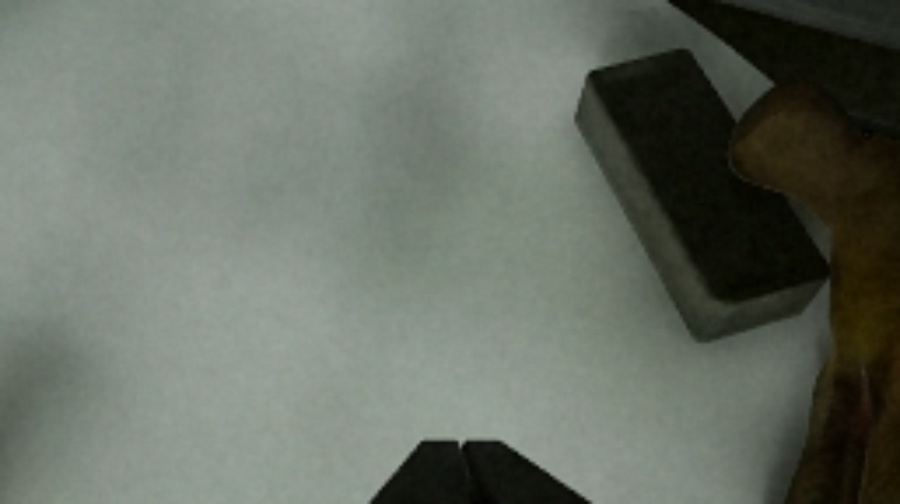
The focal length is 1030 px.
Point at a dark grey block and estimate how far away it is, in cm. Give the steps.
Location: (653, 145)
Opposite edges: (627, 61), (772, 321)
Size in pixels = √((772 − 627)² + (321 − 61)²) = 298 px
Real size ≈ 12.8 cm
Distance = focal length × real size / size in pixels = 1030 × 12.8 / 298 = 44.2 cm
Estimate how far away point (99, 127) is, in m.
0.463
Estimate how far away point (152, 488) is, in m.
0.380
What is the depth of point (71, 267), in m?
0.427
